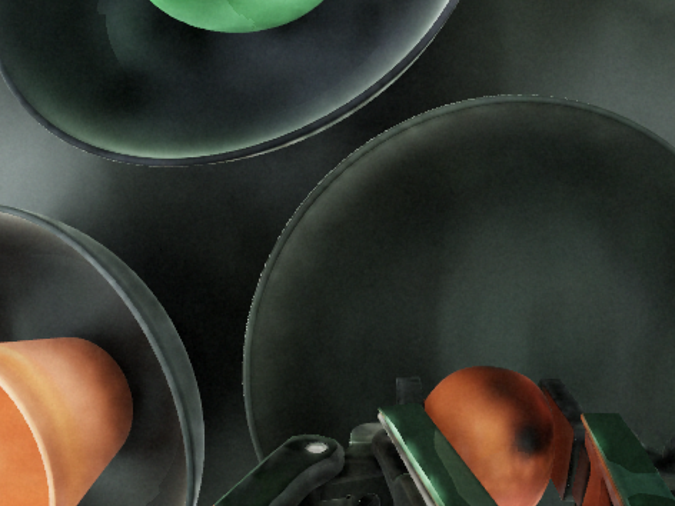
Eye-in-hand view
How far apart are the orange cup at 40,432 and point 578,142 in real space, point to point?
18.9 cm

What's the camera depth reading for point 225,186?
22.9 cm

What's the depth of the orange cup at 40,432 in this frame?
14.8 cm

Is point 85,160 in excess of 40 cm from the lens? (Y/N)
N

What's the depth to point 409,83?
22.0 cm

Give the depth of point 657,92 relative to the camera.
20.9 cm

